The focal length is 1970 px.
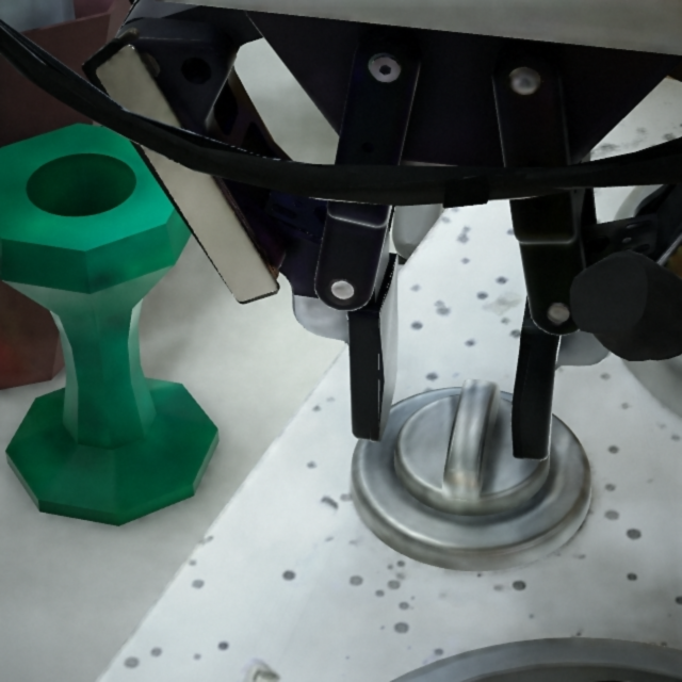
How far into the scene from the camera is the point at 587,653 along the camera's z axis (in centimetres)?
38.5

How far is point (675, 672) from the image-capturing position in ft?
1.250

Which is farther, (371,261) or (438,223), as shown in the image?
(438,223)

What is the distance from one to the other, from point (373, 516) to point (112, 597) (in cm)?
78.1

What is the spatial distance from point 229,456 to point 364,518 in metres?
0.853

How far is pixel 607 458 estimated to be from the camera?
0.445 meters

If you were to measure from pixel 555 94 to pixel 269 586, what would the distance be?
0.127 metres

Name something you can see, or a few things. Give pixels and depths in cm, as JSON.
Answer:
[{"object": "hob knob", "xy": [463, 432], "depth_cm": 42.2}]

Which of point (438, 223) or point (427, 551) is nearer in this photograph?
point (427, 551)

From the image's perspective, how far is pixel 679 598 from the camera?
0.412 metres

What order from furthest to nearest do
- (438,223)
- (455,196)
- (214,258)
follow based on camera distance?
1. (438,223)
2. (214,258)
3. (455,196)

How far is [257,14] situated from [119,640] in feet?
2.749

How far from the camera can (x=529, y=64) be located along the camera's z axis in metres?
0.350

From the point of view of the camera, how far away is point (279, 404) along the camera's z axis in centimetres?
131.6

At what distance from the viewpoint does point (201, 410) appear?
1295 millimetres

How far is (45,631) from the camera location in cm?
116.4

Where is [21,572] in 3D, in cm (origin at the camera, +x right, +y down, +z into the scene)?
(-19.4, 14.1, 120.1)

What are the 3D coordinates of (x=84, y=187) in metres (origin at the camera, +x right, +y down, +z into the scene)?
(-0.154, -0.093, 1.187)
